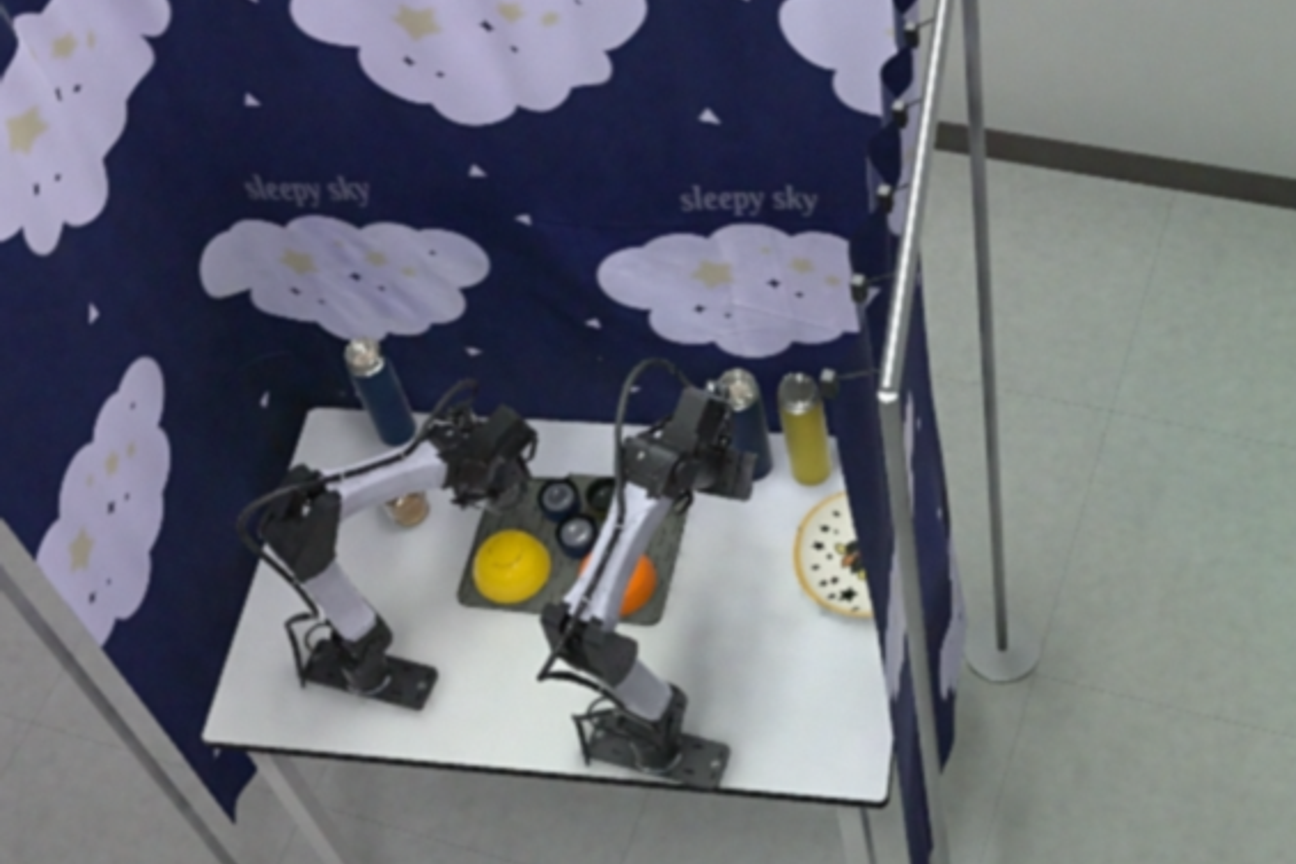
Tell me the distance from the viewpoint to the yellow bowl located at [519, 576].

310 cm from the camera.

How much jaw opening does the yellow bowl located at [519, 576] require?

About 11 cm, judging by the image.

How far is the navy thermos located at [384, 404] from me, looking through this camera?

It's about 324 cm away.

